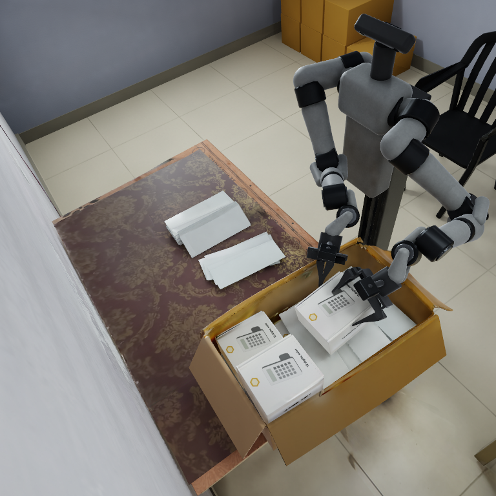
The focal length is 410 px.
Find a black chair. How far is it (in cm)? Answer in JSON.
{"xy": [471, 133], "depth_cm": 235.4}
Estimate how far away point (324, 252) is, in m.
0.975
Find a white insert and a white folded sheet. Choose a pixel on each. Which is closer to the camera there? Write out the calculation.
White insert: at (222, 278), depth ~ 140.8 cm
White folded sheet: at (205, 208), depth ~ 158.7 cm
Depths: 140.8 < 158.7
Closer to the camera: white insert
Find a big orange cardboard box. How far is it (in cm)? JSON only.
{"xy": [412, 361], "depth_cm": 101.4}
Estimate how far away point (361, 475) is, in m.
1.742
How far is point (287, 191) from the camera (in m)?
2.807
